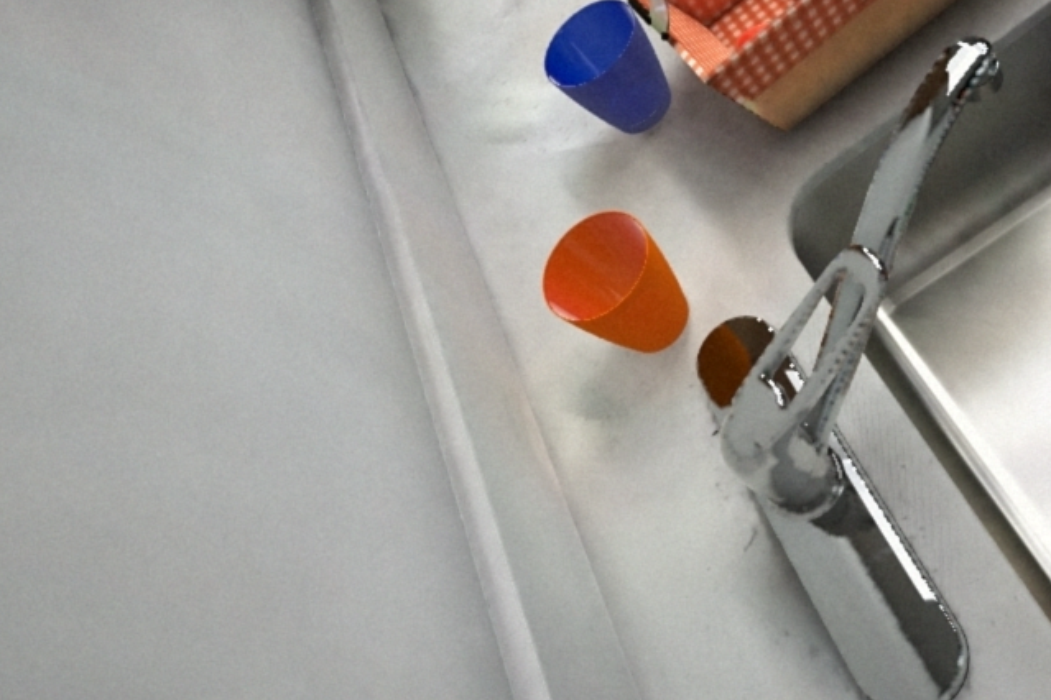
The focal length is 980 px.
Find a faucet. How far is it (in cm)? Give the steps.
Pixel: (829, 526)
Edge pixels: (817, 609), (914, 550)
Size in the image = sqrt((914 - 817)^2 + (609 - 550)^2) = 114 px
True size ≈ 5.8 cm
Depth = focal length * true size / size in the image = 980 * 5.8 / 114 = 49.9 cm
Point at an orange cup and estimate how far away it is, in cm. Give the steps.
Pixel: (615, 293)
Edge pixels: (555, 246), (689, 313)
Size in the image = sqrt((689 - 555)^2 + (313 - 246)^2) = 150 px
True size ≈ 9.7 cm
Depth = focal length * true size / size in the image = 980 * 9.7 / 150 = 63.4 cm
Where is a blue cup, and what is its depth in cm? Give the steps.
Pixel: (617, 78)
Edge pixels: (572, 16), (647, 129)
Size in the image = sqrt((647 - 572)^2 + (129 - 16)^2) = 136 px
True size ≈ 10.0 cm
Depth = focal length * true size / size in the image = 980 * 10.0 / 136 = 72.1 cm
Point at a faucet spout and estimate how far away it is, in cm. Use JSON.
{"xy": [931, 105], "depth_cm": 44.3}
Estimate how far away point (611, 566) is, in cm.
60.1
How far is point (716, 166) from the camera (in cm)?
69.6
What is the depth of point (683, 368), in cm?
63.6
